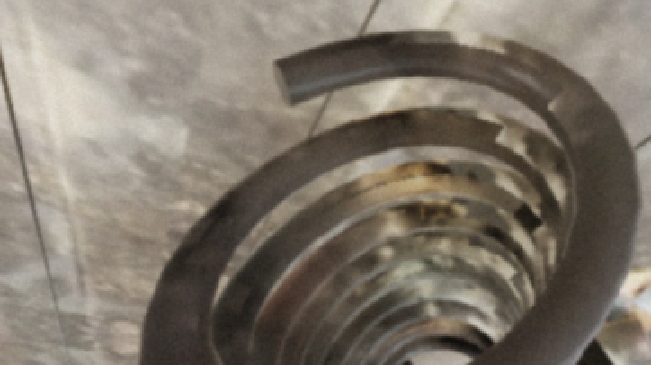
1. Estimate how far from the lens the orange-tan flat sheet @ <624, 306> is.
Approx. 407 mm
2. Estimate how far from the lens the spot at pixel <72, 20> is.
Approx. 302 mm
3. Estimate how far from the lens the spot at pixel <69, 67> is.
Approx. 334 mm
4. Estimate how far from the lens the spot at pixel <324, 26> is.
Approx. 255 mm
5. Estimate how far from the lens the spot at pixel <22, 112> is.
Approx. 383 mm
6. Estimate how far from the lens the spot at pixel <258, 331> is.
Approx. 94 mm
